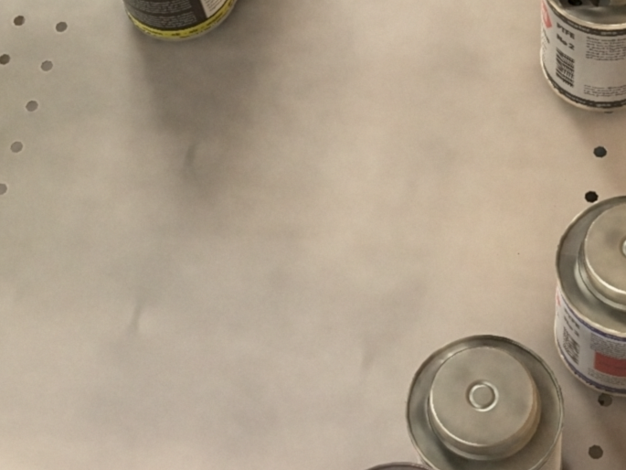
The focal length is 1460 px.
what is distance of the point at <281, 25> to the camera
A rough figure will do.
79 centimetres
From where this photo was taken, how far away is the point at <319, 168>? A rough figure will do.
75 centimetres
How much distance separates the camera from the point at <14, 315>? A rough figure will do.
74 centimetres
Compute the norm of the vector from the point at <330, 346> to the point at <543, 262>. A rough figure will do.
11 centimetres
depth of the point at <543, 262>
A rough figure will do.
71 centimetres
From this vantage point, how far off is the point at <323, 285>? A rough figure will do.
72 centimetres
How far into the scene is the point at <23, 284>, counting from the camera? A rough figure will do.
75 centimetres
